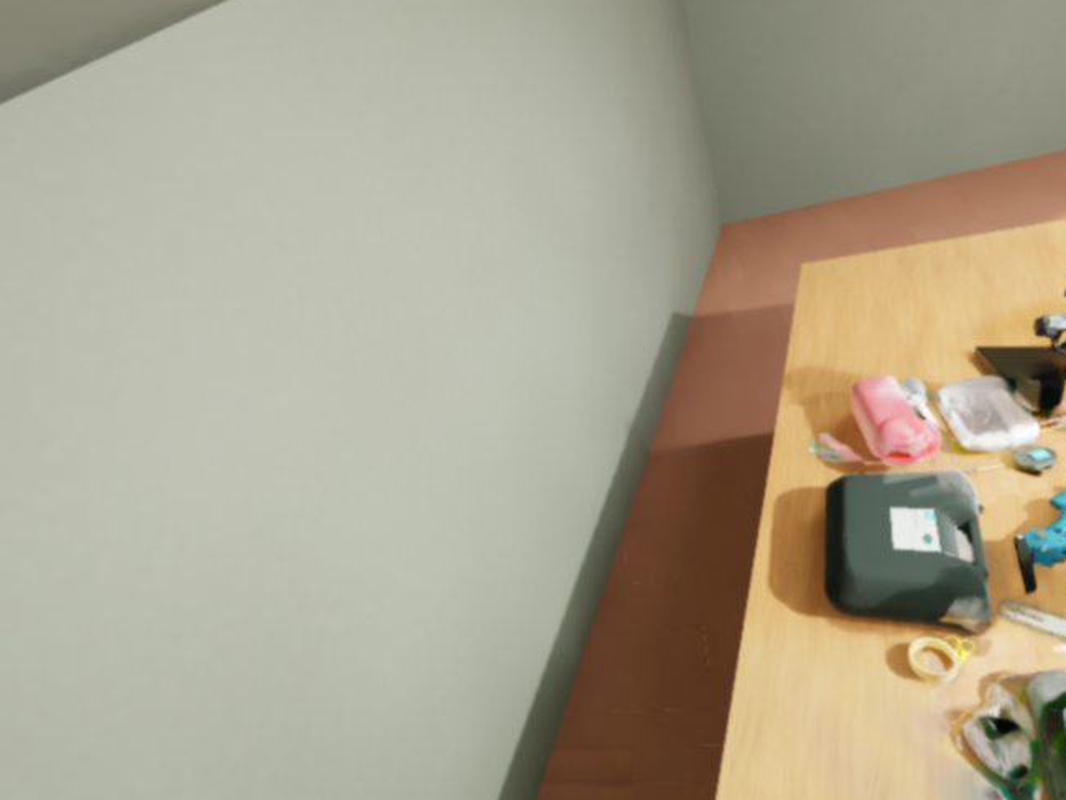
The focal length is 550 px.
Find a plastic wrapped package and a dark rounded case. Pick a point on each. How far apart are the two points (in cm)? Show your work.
Plastic wrapped package: at (991, 423), depth ≈ 147.5 cm
Dark rounded case: at (887, 560), depth ≈ 129.9 cm
Difference across the image ≈ 52.5 cm
Depth difference = 147.5 - 129.9 = 17.6 cm
Straight-line distance = √(difference across the image² + depth difference²) = √(52.5² + 17.6²) = 55.4 cm
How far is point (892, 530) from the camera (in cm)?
133.9
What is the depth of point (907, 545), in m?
1.302
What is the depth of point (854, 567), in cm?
132.1
